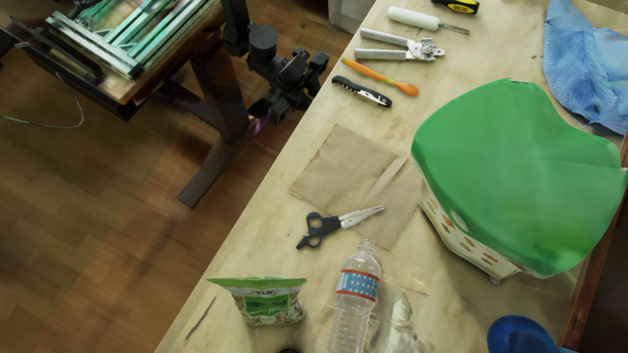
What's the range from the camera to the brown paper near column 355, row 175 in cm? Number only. 95.0
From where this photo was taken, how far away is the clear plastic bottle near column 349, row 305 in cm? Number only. 79.8
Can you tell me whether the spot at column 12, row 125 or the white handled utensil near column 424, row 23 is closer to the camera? white handled utensil near column 424, row 23
